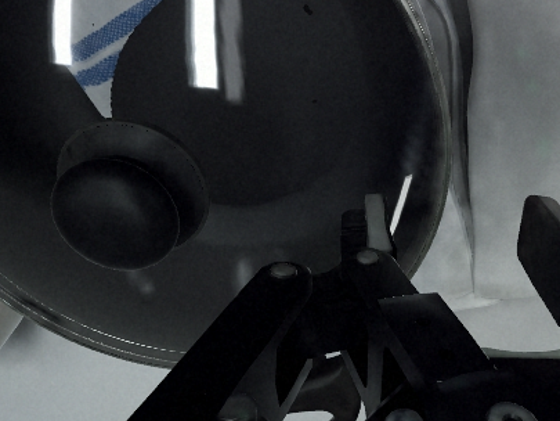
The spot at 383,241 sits 131 mm from the camera.
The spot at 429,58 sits 197 mm from the camera.
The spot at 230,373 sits 90 mm from the camera.
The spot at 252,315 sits 105 mm from the camera.
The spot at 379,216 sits 144 mm from the camera.
